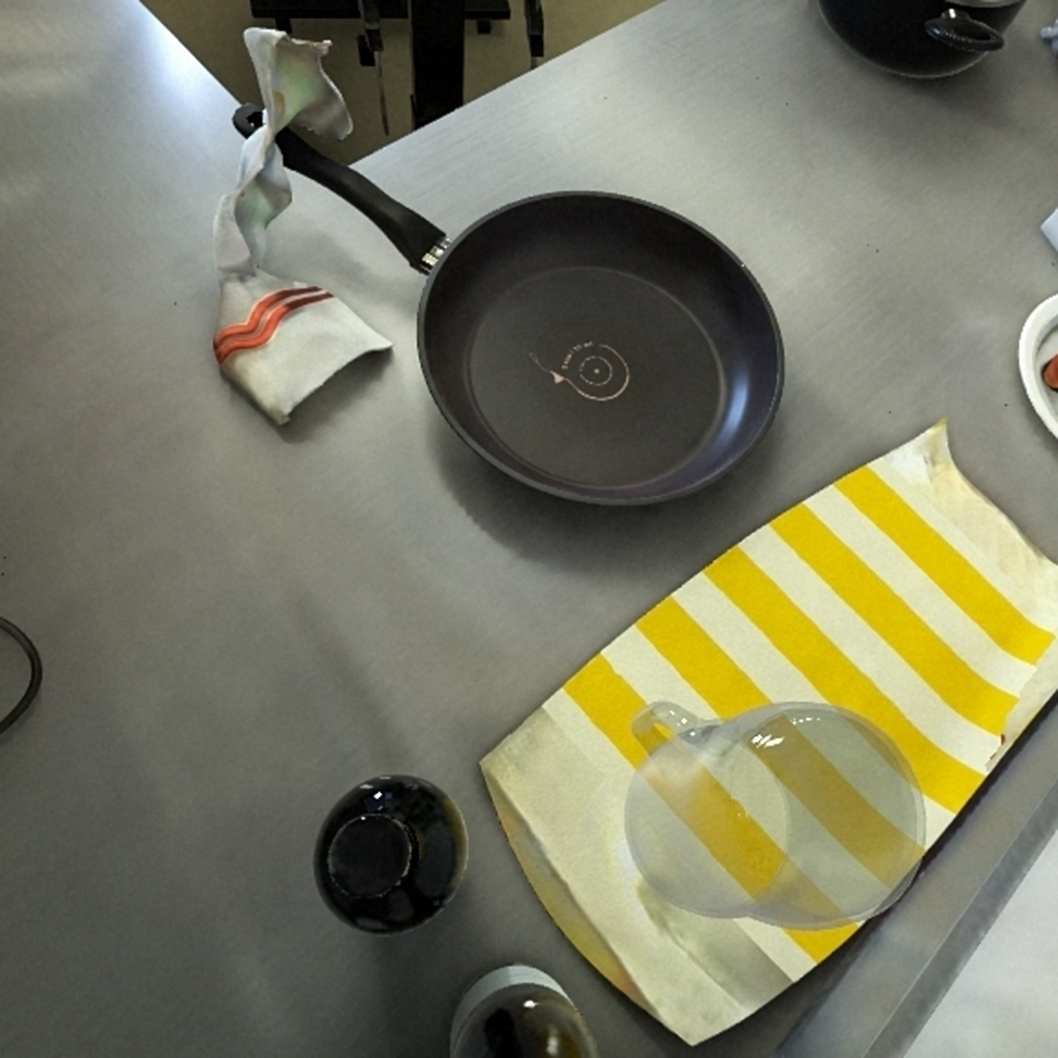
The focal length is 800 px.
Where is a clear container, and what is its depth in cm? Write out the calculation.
Position in the image: (757, 821)
Edge pixels: (775, 703), (775, 925)
Apparent size = 925 − 703 = 222 px
Physical size ≈ 10.9 cm
Distance from the camera = focal length × physical size / apparent size = 800 × 10.9 / 222 = 39.3 cm
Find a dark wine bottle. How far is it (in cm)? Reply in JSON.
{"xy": [364, 838], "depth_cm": 28.2}
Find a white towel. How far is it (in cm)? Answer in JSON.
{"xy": [254, 331], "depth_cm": 64.6}
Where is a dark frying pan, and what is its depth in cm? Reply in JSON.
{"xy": [630, 370], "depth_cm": 72.6}
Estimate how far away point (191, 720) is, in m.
0.56
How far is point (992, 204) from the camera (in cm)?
89.3
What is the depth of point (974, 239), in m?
0.87
